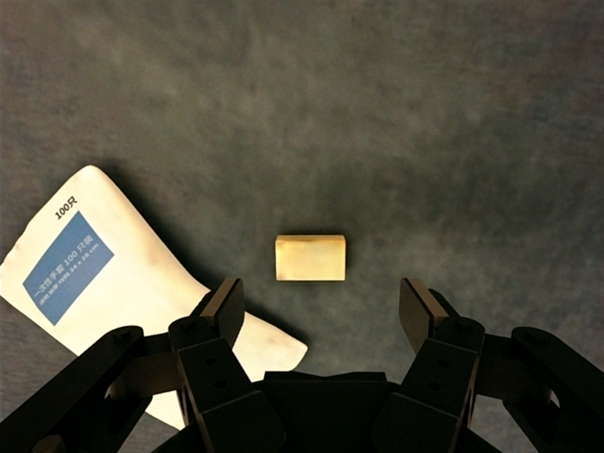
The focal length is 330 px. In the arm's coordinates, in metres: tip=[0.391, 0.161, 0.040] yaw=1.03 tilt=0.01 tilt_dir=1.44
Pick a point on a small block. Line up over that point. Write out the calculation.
Small block: pixel (309, 255)
Going straight down, the gripper lands at: (319, 263)
Gap right in the picture ≈ -0.005 m
Gap up in the picture ≈ 0.005 m
Picture right, in the arm's axes = (cos(yaw), sin(yaw)) = (cos(1.03), sin(1.03)) = (0.515, 0.857)
Picture up, in the arm's axes = (-sin(yaw), cos(yaw)) = (-0.857, 0.515)
Move = gap right × picture right + gap up × picture up = -0.005 × (0.515, 0.857) + 0.005 × (-0.857, 0.515) = (-0.007, -0.002) m
Target = tip + move = (0.391, 0.161) + (-0.007, -0.002) = (0.384, 0.159) m
Length of the move = √((-0.007)² + (-0.002)²) = 0.007 m
Already lined up (within 0.02 m)? 0.007 < 0.02, so yes
